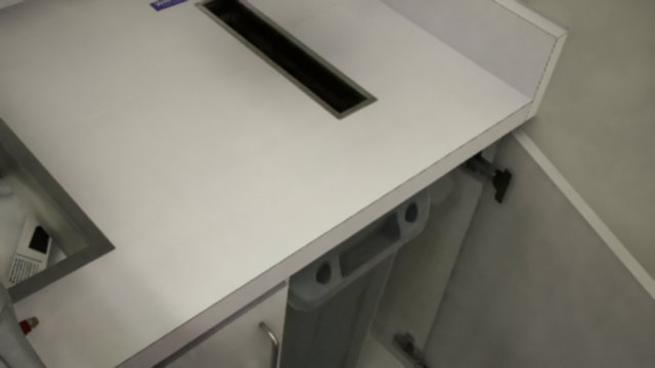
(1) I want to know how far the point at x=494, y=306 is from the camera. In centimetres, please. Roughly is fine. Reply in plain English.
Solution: It's about 119 cm away.
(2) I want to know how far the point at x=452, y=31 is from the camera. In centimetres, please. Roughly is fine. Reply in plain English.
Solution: It's about 106 cm away.
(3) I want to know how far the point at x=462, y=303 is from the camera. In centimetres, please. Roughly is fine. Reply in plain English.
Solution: It's about 128 cm away.
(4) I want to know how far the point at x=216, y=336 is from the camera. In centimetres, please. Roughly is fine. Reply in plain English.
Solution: It's about 77 cm away.
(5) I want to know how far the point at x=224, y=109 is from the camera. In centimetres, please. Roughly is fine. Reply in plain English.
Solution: It's about 93 cm away.
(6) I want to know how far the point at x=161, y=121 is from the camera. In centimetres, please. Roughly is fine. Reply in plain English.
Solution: It's about 90 cm away.
